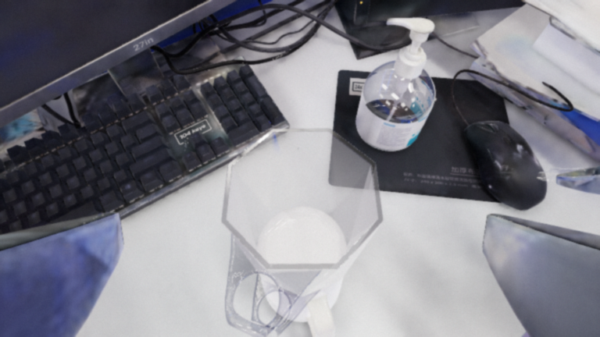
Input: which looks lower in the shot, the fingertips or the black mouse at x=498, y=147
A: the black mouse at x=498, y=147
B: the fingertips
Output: B: the fingertips
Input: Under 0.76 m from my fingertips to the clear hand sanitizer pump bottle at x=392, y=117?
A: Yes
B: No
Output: A: Yes
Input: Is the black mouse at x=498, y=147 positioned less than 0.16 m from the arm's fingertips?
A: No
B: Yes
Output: A: No
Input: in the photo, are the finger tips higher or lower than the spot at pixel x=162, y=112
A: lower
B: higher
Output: A: lower
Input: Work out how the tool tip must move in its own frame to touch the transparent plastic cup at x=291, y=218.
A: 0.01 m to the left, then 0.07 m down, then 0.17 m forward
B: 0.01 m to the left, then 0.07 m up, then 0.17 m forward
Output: A: 0.01 m to the left, then 0.07 m down, then 0.17 m forward
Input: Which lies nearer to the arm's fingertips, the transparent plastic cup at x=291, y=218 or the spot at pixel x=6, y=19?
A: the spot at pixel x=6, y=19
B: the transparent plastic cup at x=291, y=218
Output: B: the transparent plastic cup at x=291, y=218
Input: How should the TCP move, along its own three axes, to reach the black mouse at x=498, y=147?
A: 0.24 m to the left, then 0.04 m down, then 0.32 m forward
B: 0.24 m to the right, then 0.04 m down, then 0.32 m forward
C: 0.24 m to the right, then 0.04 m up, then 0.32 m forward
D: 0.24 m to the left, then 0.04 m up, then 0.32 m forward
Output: B: 0.24 m to the right, then 0.04 m down, then 0.32 m forward
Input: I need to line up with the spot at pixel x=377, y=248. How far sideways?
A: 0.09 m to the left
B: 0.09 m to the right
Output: B: 0.09 m to the right
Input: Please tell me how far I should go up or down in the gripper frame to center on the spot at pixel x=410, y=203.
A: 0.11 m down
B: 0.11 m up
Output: A: 0.11 m down
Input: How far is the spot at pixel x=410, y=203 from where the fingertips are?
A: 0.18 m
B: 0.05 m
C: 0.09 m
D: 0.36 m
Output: D: 0.36 m
